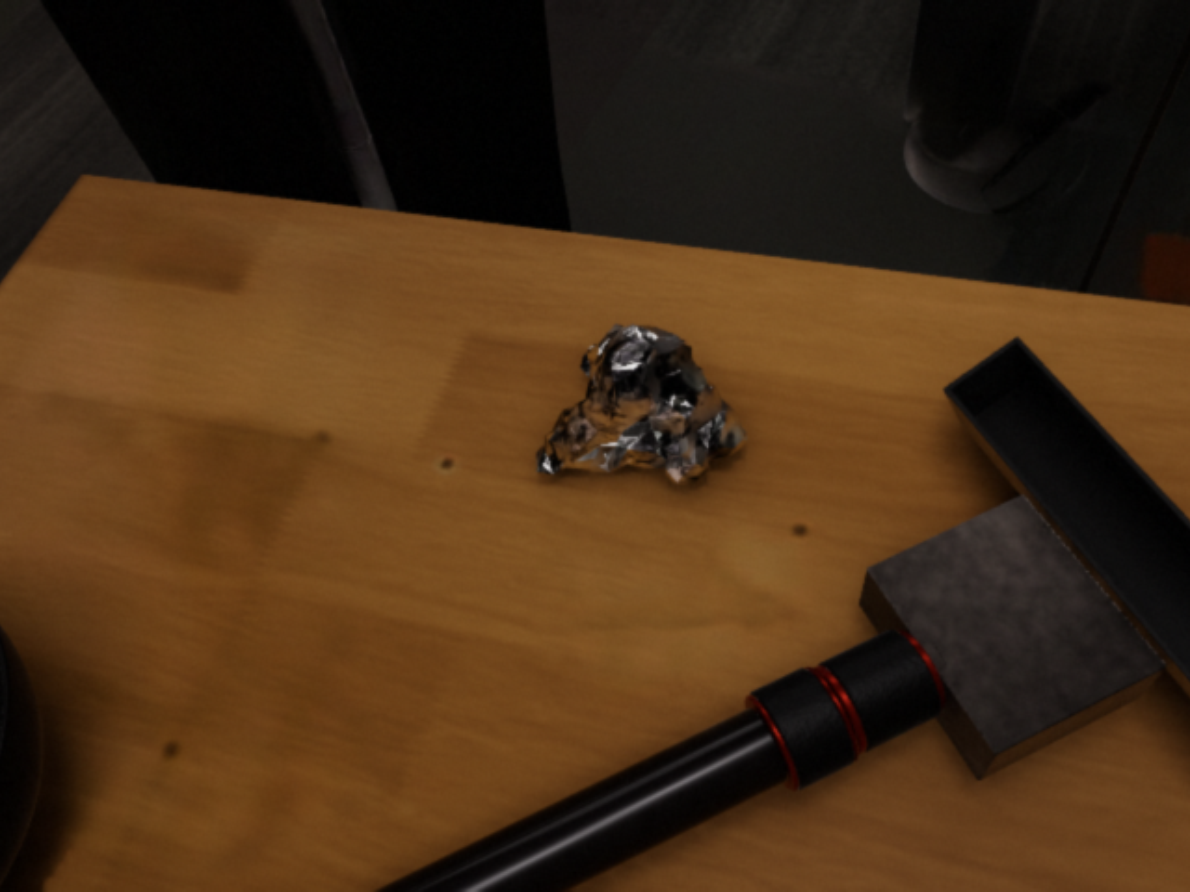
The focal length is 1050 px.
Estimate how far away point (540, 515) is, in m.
0.456
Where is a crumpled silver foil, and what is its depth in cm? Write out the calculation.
Position in the image: (607, 417)
Edges: (640, 466), (646, 325)
Span in the image = √((646 - 640)² + (466 - 325)²) = 141 px
True span ≈ 6.1 cm
Distance = focal length × true span / span in the image = 1050 × 6.1 / 141 = 45.4 cm
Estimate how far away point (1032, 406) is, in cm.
43.3
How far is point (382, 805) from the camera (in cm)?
39.4
